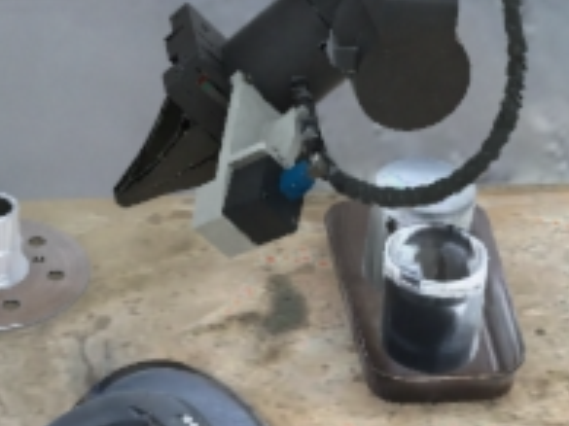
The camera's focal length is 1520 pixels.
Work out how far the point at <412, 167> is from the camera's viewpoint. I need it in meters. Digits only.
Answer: 0.856
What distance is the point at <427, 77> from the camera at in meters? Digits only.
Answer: 0.715
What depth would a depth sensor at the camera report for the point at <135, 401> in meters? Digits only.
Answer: 0.710
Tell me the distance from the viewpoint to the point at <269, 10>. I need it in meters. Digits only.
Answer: 0.793
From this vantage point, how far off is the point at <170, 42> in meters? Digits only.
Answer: 0.796
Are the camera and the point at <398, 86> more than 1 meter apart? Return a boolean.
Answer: False
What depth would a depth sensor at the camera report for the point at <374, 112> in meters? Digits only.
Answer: 0.722
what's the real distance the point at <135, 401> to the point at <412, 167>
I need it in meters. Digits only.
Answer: 0.231
